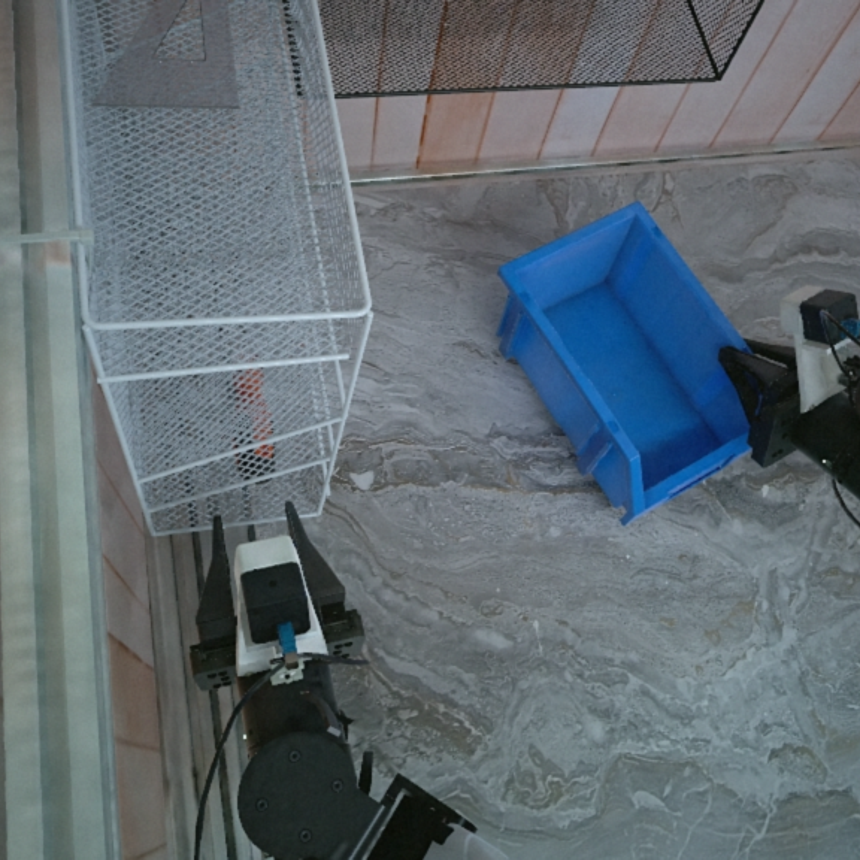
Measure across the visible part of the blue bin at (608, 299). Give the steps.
Physical span ≈ 24.8 cm
Edges: (553, 240), (709, 477)
Span in pixels = √((709 - 553)² + (477 - 240)²) = 284 px
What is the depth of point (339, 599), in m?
0.562
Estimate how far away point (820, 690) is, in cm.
80.7
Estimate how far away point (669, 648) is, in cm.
79.8
